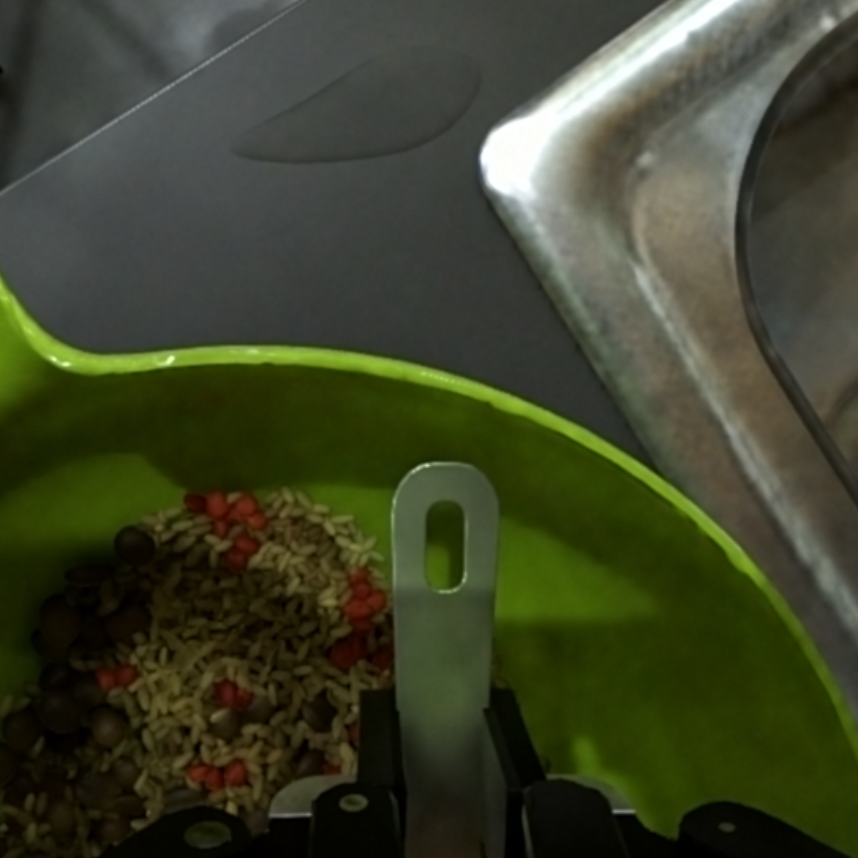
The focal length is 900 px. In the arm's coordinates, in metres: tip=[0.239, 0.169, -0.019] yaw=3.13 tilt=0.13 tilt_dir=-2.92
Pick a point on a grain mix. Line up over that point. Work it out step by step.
Grain mix: pixel (278, 735)
Where the gripper would land: (403, 668)
Error right in the image ≈ -0.028 m
Error up in the image ≈ -0.014 m
Image right, in the arm's axes = (cos(yaw), sin(yaw)) = (cos(3.13), sin(3.13)) = (-1.000, 0.012)
Image up, in the arm's axes = (-sin(yaw), cos(yaw)) = (-0.012, -1.000)
Move = error right × image right + error up × image up = -0.028 × (-1.000, 0.012) + (-0.014) × (-0.012, -1.000) = (0.028, 0.014) m
New position = tip + move = (0.239, 0.169) + (0.028, 0.014) = (0.267, 0.183) m
Distance to move = √(0.028² + 0.014²) = 0.031 m
Already lined up (within 0.02 m)? 0.031 ≥ 0.02, so no
